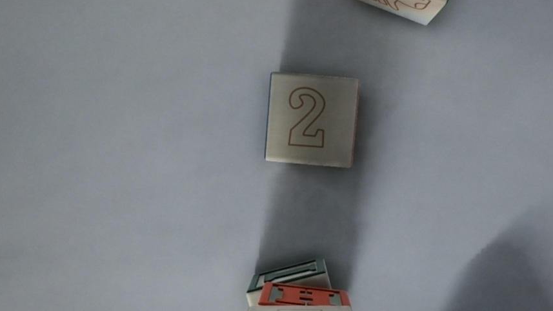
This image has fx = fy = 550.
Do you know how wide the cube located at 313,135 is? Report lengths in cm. roughly 3.0 centimetres
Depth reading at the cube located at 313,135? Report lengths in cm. About 18.8 centimetres from the camera.
